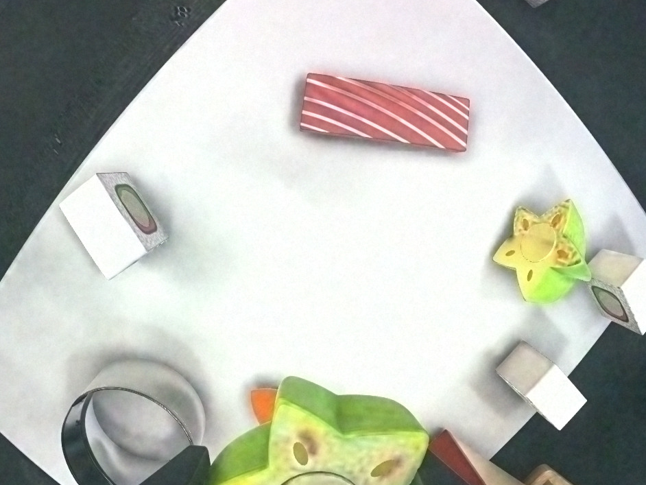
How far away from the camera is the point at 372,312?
20.9 centimetres

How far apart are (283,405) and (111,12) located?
199mm

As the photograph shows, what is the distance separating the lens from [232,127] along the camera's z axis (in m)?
0.189

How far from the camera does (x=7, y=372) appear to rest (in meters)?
0.196

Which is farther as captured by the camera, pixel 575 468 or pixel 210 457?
pixel 575 468

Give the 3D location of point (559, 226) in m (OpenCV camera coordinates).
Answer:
(0.106, -0.006, 0.179)

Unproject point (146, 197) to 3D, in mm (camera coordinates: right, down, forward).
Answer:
(-81, -20, 190)

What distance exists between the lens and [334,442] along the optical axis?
3.13 inches

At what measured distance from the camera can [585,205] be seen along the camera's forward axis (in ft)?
0.696

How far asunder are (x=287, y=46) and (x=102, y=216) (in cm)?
10.9

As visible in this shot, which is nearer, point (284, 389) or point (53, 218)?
point (284, 389)

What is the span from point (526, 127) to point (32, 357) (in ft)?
0.933

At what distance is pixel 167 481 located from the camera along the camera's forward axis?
7.4cm

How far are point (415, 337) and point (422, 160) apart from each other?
0.086 metres

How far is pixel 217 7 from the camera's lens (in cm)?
18.5

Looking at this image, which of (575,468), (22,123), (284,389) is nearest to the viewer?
(284,389)

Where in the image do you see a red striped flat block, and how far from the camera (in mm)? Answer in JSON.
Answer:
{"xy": [435, 112], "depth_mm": 185}

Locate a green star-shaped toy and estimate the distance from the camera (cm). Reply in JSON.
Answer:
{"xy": [295, 470], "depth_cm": 7.9}

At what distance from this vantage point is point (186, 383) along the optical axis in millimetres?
202

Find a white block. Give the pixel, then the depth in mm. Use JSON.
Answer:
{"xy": [114, 240], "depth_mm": 154}
